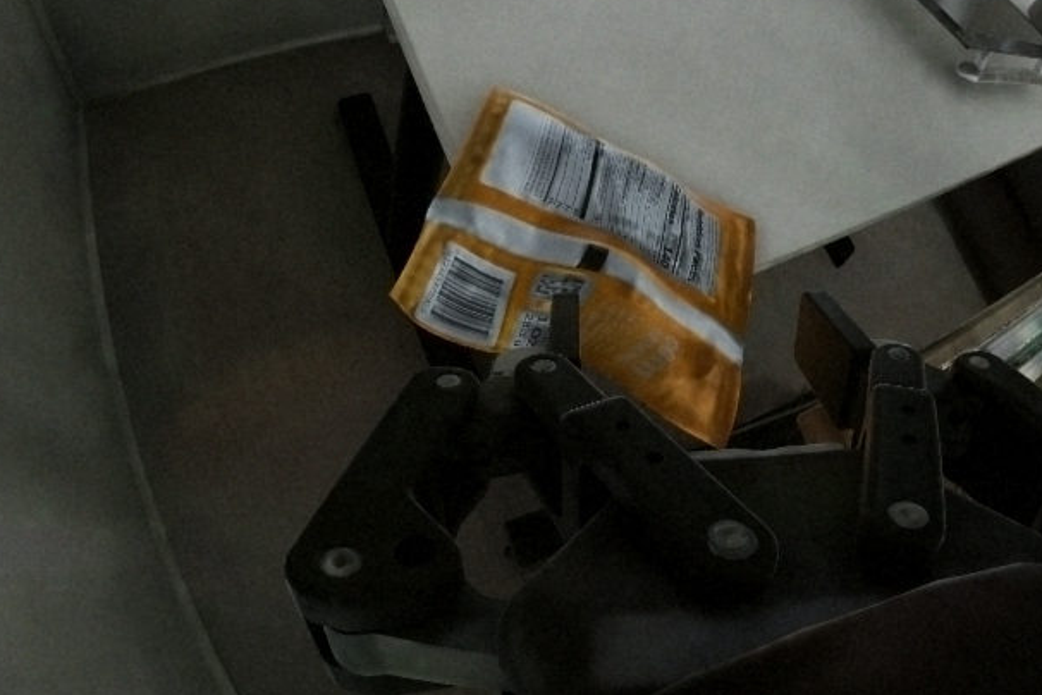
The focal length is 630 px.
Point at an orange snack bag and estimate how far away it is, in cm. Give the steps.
Position in the image: (544, 191)
Endpoints: (436, 195), (744, 339)
Span in pixels = sqrt((744 - 436)^2 + (339 - 195)^2) = 340 px
Real span ≈ 14.6 cm
Distance = focal length * real span / span in pixels = 630 * 14.6 / 340 = 27.1 cm
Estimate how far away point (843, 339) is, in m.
0.135
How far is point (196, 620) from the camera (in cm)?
69.4
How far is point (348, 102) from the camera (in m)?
1.115
